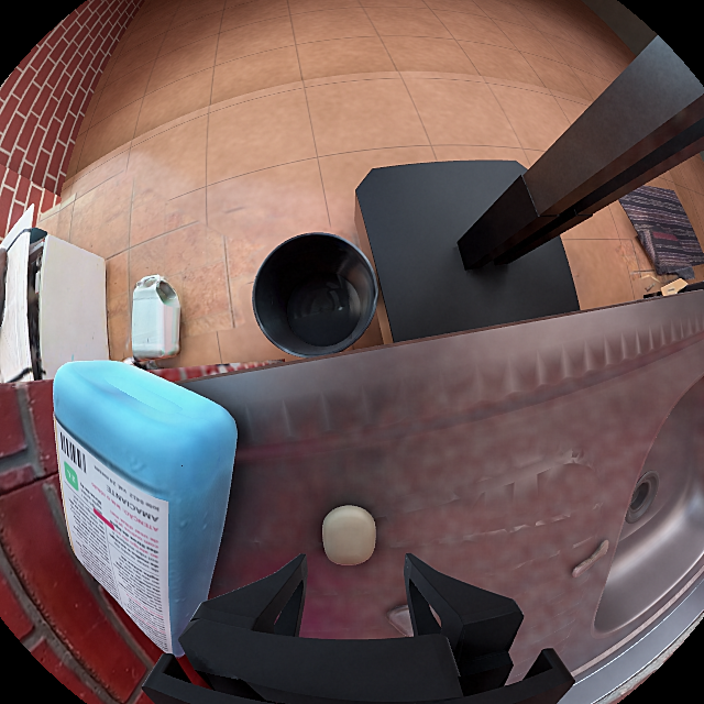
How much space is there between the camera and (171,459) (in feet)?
0.290

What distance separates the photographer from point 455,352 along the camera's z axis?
148 mm

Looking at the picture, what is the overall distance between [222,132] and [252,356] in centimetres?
97.8

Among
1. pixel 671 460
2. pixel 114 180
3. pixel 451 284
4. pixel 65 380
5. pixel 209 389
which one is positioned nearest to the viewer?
pixel 65 380

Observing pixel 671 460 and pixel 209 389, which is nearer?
pixel 209 389

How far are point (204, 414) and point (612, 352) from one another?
24.0 cm

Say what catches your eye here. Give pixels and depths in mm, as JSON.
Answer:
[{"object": "steel sink basin", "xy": [630, 553], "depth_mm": 258}, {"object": "black bucket", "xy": [300, 286], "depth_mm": 970}, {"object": "blue plastic jug", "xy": [113, 418], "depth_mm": 87}, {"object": "white jug", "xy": [161, 301], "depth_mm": 852}]

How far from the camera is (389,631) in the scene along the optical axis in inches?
6.05

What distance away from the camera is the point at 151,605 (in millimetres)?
89

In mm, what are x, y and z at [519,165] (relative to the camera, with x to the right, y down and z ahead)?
(537, -596, 740)

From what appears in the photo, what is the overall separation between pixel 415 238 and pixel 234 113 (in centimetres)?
104.2

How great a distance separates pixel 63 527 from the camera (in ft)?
0.380

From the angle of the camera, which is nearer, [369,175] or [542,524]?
[542,524]

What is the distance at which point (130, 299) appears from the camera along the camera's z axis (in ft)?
3.191

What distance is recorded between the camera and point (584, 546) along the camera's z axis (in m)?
0.154

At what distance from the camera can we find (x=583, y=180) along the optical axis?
0.266 meters

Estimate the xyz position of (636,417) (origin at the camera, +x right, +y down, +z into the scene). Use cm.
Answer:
(21.9, 5.0, 15.7)

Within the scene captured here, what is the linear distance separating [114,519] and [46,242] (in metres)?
1.181
